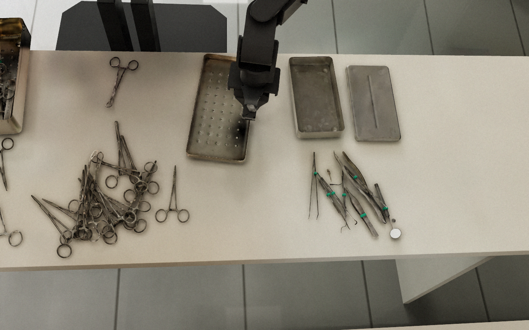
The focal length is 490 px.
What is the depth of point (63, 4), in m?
2.157
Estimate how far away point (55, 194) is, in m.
0.976
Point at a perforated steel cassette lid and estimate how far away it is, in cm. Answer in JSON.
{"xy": [214, 66], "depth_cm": 113.9}
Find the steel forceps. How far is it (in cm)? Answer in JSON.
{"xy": [376, 206], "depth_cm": 100.6}
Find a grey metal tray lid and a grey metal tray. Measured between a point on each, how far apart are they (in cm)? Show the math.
Grey metal tray lid: at (370, 120), depth ≈ 109.8 cm
Grey metal tray: at (318, 80), depth ≈ 114.5 cm
Gap in the image plane ≈ 14.8 cm
Depth gap = 114.5 − 109.8 = 4.7 cm
Straight-line distance = √(gap in the image plane² + depth gap²) = √(14.8² + 4.7²) = 15.5 cm
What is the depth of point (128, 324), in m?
1.602
